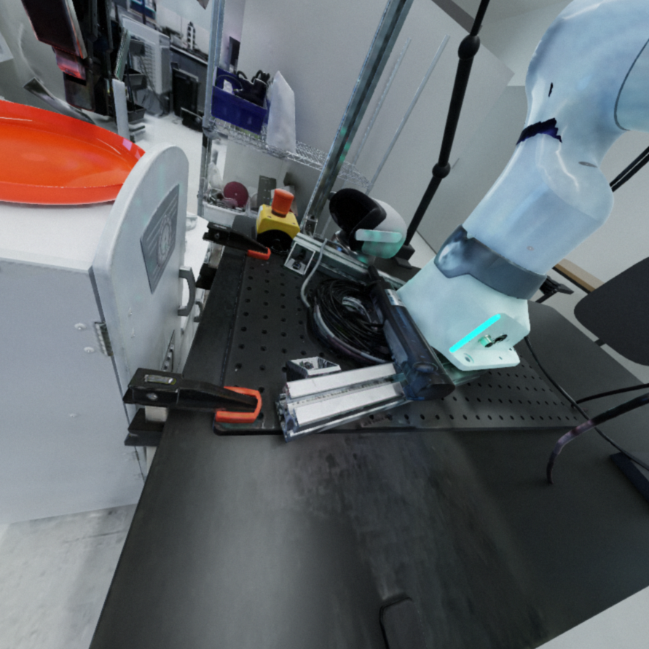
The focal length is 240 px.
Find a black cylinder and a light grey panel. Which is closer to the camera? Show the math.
Black cylinder: at (414, 356), depth ≈ 26.7 cm
Light grey panel: at (137, 330), depth ≈ 24.1 cm
Comparison: 24.1 < 26.7
Closer to the camera: light grey panel
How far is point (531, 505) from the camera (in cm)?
27.8
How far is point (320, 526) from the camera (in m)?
0.193
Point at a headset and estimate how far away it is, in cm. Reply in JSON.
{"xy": [380, 232], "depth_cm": 42.8}
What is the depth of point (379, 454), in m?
0.255
